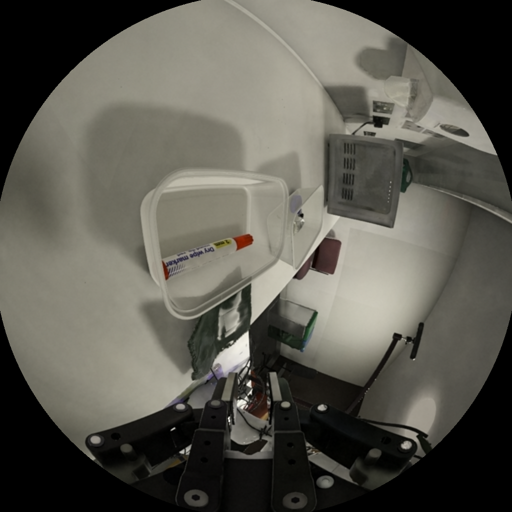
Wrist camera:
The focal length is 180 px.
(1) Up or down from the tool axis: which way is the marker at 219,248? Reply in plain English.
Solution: Move the gripper up.
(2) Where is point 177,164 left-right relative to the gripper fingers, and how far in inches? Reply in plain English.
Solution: About 3in left.
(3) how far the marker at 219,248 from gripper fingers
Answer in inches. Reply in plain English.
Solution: 5in.
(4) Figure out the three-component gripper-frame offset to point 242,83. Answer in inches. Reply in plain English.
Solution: 1in left, 13in up and 0in forward.
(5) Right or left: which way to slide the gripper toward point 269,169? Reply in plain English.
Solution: right
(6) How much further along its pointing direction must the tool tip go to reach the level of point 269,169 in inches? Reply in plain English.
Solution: 5in or so.
